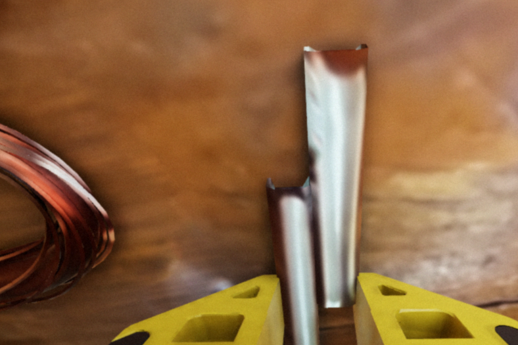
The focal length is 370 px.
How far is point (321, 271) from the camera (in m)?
0.085
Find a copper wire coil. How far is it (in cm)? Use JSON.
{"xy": [25, 161], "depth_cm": 6.7}
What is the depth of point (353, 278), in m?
0.087
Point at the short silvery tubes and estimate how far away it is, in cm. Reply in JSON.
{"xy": [286, 203], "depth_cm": 7.5}
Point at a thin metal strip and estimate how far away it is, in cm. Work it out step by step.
Location: (342, 184)
Opposite edges: (309, 175), (362, 175)
Size in the image = 362 - 309 = 53 px
Real size ~ 1.1 cm
Distance from the camera = focal length * real size / size in the image = 370 * 1.1 / 53 = 7.7 cm
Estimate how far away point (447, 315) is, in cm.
6.9
